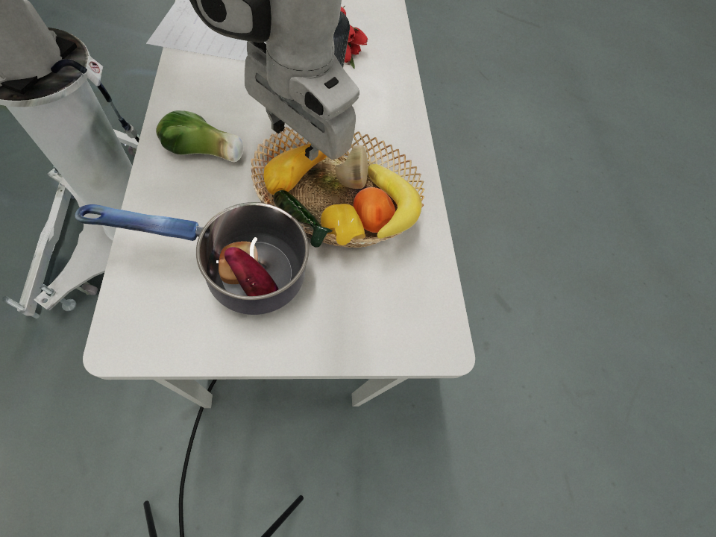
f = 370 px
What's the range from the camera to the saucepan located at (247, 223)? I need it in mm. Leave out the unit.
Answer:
609
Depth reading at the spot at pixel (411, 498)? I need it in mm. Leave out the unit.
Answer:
1185
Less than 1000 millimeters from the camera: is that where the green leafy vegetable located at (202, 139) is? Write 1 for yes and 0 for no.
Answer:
1
